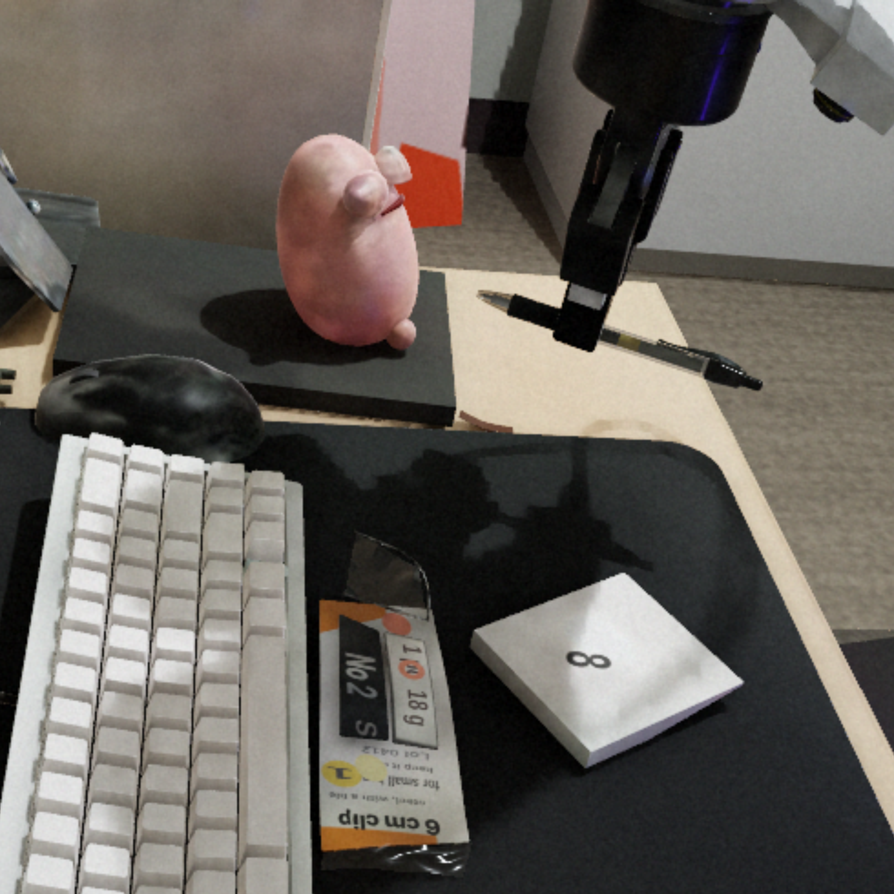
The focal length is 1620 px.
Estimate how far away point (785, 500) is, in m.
2.217
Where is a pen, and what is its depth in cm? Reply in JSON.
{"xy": [624, 342], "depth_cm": 77.4}
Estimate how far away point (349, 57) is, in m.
1.031
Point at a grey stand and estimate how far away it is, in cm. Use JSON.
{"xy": [26, 258], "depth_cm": 85.6}
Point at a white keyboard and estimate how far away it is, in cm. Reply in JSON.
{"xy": [148, 606], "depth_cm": 67.0}
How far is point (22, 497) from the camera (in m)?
0.769
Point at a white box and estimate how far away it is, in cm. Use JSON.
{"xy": [573, 655], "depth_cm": 72.7}
